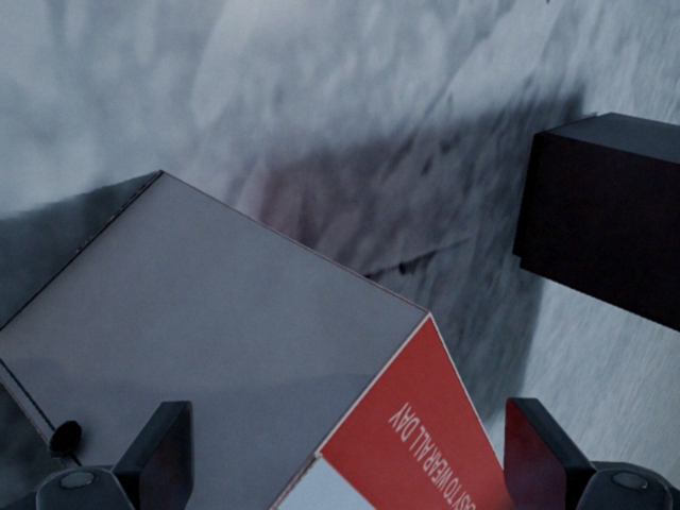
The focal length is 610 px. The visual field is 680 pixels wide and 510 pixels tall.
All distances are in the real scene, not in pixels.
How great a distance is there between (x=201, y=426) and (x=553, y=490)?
4.62 inches

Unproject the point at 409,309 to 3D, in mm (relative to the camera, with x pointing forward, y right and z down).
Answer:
(192, 22, 17)

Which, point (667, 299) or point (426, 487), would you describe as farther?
point (667, 299)

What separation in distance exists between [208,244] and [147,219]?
0.140 feet

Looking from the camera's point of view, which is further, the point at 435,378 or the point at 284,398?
the point at 435,378

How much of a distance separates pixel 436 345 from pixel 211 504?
0.08 m

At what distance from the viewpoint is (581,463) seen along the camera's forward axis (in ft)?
0.35

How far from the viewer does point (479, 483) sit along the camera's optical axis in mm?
275

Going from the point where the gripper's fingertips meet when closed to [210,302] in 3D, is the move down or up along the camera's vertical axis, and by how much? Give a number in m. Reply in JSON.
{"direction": "up", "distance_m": 0.025}

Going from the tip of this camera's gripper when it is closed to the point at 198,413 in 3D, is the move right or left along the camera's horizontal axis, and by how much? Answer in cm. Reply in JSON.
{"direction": "left", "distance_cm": 4.8}

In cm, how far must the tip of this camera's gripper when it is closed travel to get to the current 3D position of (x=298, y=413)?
3.6

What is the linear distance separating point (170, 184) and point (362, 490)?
0.16 m

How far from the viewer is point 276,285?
0.717ft

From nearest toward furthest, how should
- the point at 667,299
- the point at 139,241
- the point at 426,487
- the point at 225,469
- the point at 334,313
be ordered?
1. the point at 225,469
2. the point at 334,313
3. the point at 426,487
4. the point at 139,241
5. the point at 667,299

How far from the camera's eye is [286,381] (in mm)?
191

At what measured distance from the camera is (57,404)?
0.731 ft

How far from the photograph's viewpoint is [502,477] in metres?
0.29

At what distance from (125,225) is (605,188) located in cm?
38.5

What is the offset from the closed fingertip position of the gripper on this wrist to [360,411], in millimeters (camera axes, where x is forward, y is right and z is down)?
(32, 4, 5)

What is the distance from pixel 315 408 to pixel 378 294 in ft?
0.14

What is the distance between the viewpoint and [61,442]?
20.5 centimetres

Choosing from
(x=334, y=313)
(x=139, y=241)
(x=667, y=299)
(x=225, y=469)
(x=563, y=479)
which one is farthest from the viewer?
(x=667, y=299)

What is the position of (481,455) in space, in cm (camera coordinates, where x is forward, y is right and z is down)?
(26.4, 6.1, 8.6)

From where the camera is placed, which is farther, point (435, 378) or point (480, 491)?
point (480, 491)

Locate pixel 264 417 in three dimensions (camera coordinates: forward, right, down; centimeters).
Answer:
(18.6, -2.3, 4.9)

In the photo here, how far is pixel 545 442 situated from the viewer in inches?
4.48

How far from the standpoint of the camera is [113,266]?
26.0 centimetres
